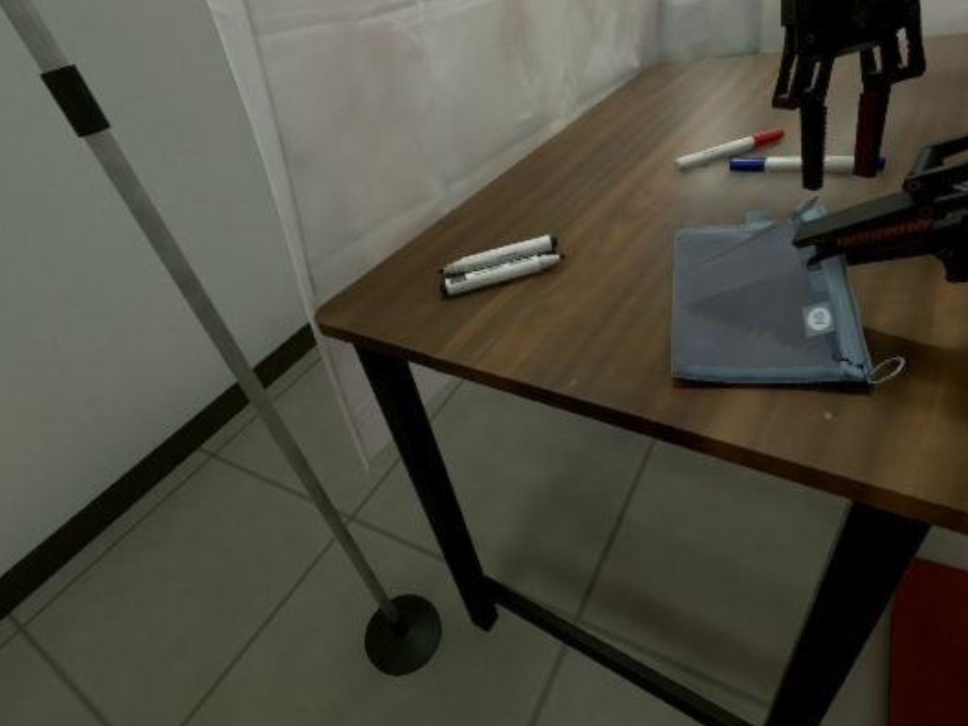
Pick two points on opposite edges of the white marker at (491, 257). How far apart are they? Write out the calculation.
True size ~ 13.6 cm
Opposite edges: (438, 272), (557, 240)
Size in the image = sqrt((557 - 438)**2 + (272 - 240)**2) = 123 px
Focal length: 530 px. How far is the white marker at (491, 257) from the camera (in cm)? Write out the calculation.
Depth = focal length * true size / size in the image = 530 * 13.6 / 123 = 58.6 cm
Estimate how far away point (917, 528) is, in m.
0.329
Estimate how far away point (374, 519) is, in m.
1.310
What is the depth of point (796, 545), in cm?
102.8
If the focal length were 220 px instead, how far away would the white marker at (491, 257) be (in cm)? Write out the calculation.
Depth = focal length * true size / size in the image = 220 * 13.6 / 123 = 24.3 cm
